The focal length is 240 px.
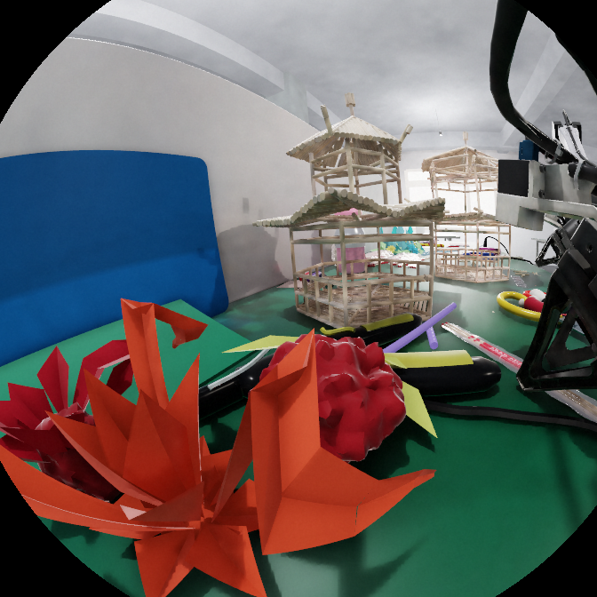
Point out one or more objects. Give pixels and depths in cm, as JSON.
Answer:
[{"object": "wooden stick pavilion model", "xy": [455, 163], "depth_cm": 39.3}, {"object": "purple tube", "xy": [421, 329], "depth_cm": 18.9}, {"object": "wrapped chopsticks", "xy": [569, 395], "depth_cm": 7.1}, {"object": "orange paper flower", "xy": [179, 502], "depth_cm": 3.6}, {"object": "pagoda model", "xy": [363, 304], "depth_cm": 22.2}]

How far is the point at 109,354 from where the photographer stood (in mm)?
99

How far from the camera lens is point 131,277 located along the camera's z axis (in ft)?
0.716

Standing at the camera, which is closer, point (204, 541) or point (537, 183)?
point (204, 541)

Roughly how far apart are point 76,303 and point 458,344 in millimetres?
350

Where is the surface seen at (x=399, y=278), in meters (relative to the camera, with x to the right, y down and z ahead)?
(0.095, -0.019, 0.217)

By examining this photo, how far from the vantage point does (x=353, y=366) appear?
0.091 m

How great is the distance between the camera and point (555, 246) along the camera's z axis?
1.019 ft

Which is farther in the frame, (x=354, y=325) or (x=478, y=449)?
(x=354, y=325)

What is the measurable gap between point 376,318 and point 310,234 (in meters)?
0.371

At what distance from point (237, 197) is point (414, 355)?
1.128 feet

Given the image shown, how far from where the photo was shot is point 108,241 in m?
0.195

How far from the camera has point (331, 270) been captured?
0.597 meters

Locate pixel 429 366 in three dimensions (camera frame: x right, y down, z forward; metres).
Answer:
(0.075, 0.040, 0.124)

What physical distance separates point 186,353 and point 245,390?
79mm

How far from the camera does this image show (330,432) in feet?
0.239

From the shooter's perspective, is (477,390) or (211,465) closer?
(211,465)

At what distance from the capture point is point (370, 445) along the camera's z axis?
0.072 metres
